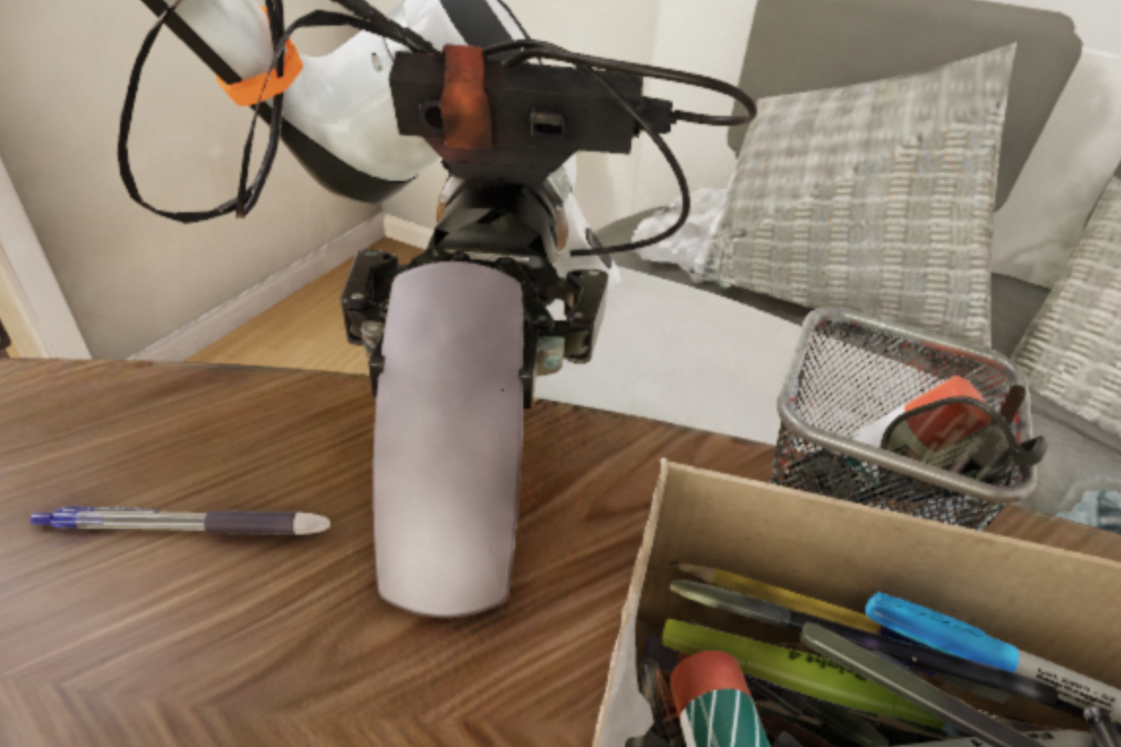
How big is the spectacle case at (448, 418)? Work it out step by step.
Physical size ≈ 16.1 cm
Endpoints: (448, 261), (448, 617)
Size in pixels = 617 - 261 = 356 px
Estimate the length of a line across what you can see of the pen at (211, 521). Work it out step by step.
Physical size ≈ 14.2 cm
Endpoints: (31, 517), (330, 524)
Size in pixels = sqrt((330 - 31)^2 + (524 - 517)^2) = 299 px
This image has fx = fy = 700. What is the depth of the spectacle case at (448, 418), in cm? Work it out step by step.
Depth = focal length * physical size / size in pixels = 700 * 16.1 / 356 = 31.7 cm
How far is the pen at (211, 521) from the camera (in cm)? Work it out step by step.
Depth = focal length * physical size / size in pixels = 700 * 14.2 / 299 = 33.2 cm
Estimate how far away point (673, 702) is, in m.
0.25
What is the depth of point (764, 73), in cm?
149.5
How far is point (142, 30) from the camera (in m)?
1.50
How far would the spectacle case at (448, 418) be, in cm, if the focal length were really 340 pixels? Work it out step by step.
Depth = focal length * physical size / size in pixels = 340 * 16.1 / 356 = 15.4 cm
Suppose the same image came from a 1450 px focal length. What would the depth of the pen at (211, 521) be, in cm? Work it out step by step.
Depth = focal length * physical size / size in pixels = 1450 * 14.2 / 299 = 68.9 cm
